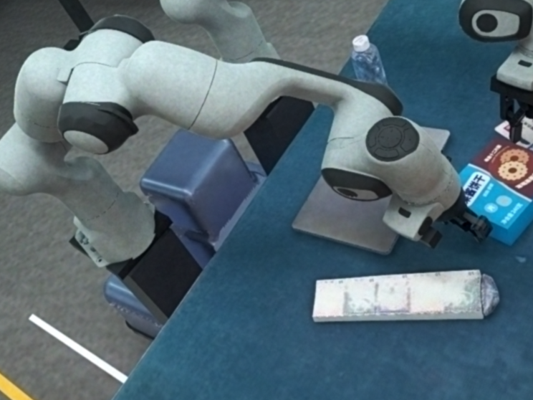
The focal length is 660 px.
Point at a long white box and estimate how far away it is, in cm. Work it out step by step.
Location: (403, 302)
Edge pixels: (315, 297), (498, 294)
Size in pixels = sqrt((498 - 315)^2 + (297 - 294)^2) = 183 px
True size: about 30.2 cm
Distance = focal length * true size / size in pixels = 660 * 30.2 / 183 = 108.9 cm
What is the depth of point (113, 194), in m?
1.362
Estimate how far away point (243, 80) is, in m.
0.922
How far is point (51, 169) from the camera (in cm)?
122.9
